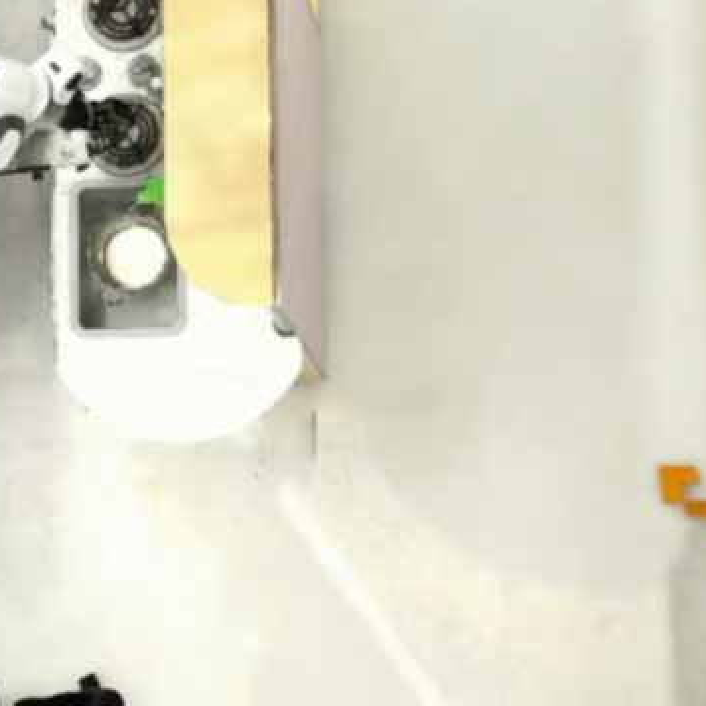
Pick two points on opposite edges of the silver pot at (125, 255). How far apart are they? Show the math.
Actual size: about 13.6 cm
Edge pixels: (114, 213), (145, 289)
Size in the image = sqrt((145 - 114)^2 + (289 - 213)^2) = 82 px
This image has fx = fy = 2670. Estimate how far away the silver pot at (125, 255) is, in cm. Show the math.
Depth = focal length * actual size / size in the image = 2670 * 13.6 / 82 = 442.8 cm
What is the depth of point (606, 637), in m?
4.59
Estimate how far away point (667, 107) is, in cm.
472.9
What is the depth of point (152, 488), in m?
4.72
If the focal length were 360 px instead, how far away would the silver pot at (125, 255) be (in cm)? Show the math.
Depth = focal length * actual size / size in the image = 360 * 13.6 / 82 = 59.7 cm
